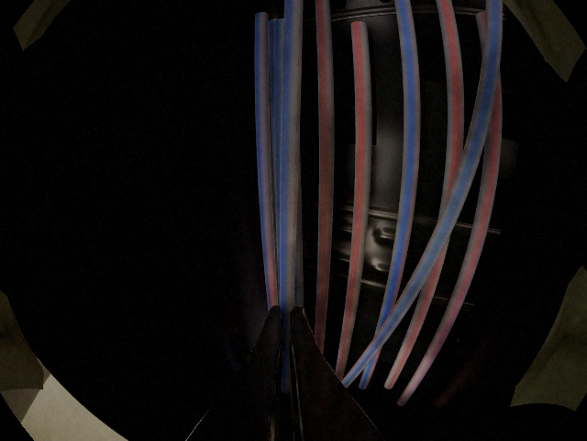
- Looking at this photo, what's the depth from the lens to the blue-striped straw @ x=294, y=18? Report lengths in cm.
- Somewhere near 5.0 centimeters.
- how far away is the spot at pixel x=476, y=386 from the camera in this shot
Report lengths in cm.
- Around 5.3 centimeters.
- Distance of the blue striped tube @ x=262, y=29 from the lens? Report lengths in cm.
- That's 7.2 centimeters.
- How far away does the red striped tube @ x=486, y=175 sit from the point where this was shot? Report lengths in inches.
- I'd estimate 2.1 inches.
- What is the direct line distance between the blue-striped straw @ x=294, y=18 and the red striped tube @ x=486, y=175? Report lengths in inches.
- ~2.9 inches
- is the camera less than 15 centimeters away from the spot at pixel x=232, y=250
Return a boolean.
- True
